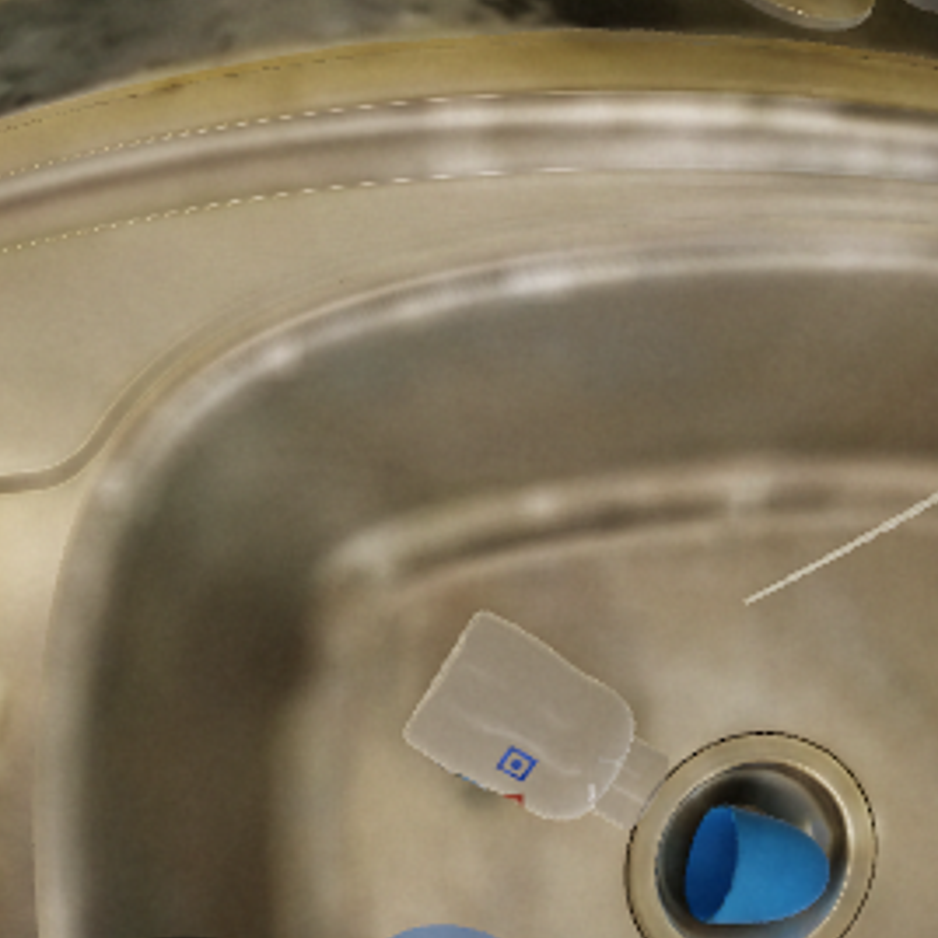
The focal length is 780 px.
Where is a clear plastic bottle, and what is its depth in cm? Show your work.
Pixel: (544, 740)
Endpoints: (509, 797), (584, 673)
Span in the image = √((584 − 509)² + (797 − 673)²) = 145 px
True span ≈ 5.2 cm
Depth = focal length × true span / span in the image = 780 × 5.2 / 145 = 28.0 cm
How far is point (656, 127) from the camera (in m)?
0.167
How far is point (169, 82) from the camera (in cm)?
16.2
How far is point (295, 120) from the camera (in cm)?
15.9
